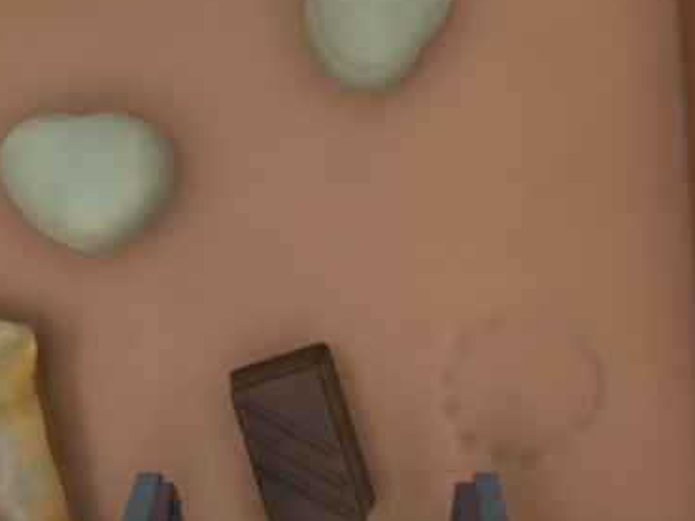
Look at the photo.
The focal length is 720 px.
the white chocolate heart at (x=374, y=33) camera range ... 14.1 cm.
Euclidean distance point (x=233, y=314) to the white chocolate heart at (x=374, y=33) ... 6.5 cm.
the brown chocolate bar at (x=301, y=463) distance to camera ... 13.9 cm.
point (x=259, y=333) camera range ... 15.5 cm.
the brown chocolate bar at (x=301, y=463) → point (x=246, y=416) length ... 1.4 cm.
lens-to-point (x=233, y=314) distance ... 15.5 cm.
